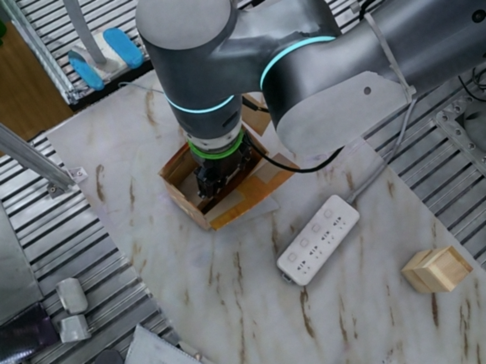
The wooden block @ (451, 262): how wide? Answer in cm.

8.8

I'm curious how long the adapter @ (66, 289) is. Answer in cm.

7.2

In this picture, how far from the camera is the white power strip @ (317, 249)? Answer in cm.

78.4

